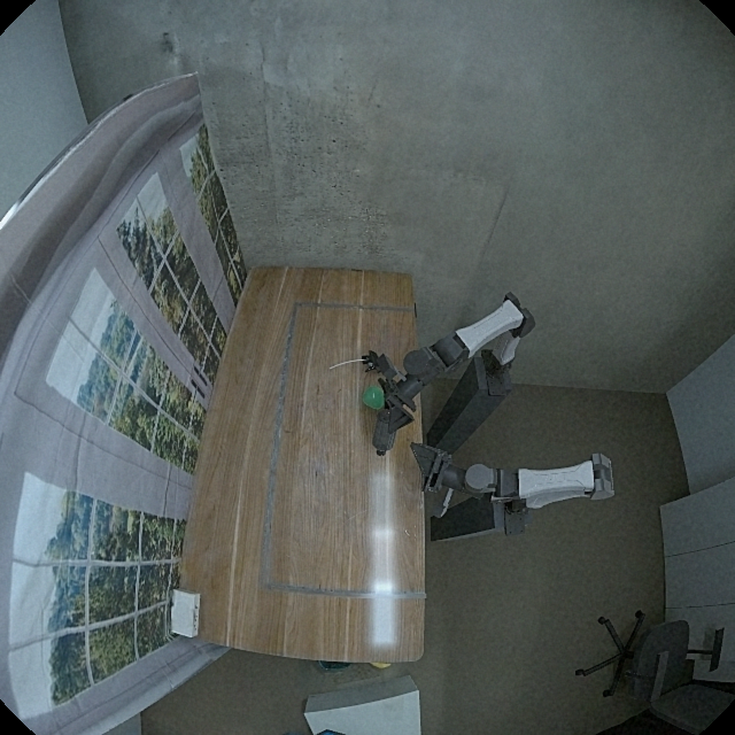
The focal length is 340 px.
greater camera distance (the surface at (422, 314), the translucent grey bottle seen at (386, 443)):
surface at (422, 314)
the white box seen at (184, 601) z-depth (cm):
71.8
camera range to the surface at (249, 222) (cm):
126.4
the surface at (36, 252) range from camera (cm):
31.6
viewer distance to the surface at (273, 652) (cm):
70.6
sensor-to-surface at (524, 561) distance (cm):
162.1
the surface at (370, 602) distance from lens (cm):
81.2
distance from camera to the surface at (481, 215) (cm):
118.9
